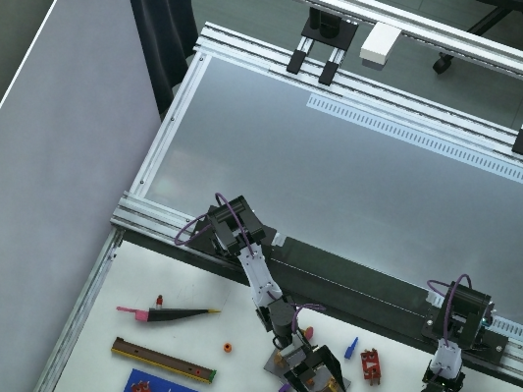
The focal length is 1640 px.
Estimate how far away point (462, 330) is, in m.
3.554
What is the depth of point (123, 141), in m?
4.002
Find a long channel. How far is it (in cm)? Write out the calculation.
Position in the image: (202, 376)
Edges: (113, 343), (213, 377)
Apparent span = √((213 - 113)² + (377 - 343)²) = 106 px
Actual span ≈ 26.3 cm
Distance from the camera = focal length · actual span / apparent span = 1640 · 26.3 / 106 = 406.9 cm
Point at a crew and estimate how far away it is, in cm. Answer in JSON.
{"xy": [372, 357], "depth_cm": 392.6}
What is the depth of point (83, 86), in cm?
357.8
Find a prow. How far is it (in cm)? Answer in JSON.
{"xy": [175, 312], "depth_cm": 400.0}
